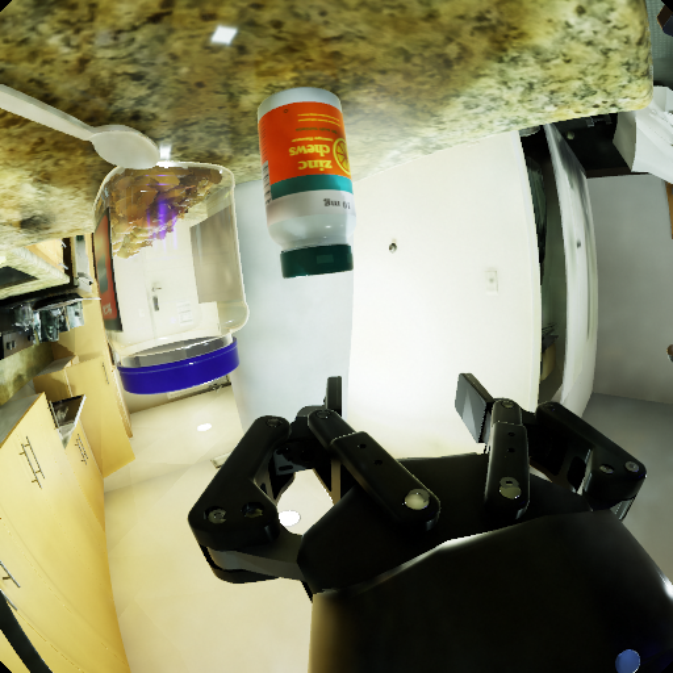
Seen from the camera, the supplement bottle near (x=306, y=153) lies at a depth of 0.142 m.
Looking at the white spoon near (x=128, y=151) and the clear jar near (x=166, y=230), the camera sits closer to the white spoon.
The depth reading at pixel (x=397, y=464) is 0.083 m.
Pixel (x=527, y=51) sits 0.093 m from the camera.
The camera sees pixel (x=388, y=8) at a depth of 0.077 m.
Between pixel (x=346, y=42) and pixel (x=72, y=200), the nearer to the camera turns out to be pixel (x=346, y=42).
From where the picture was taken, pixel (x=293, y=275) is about 0.162 m away.
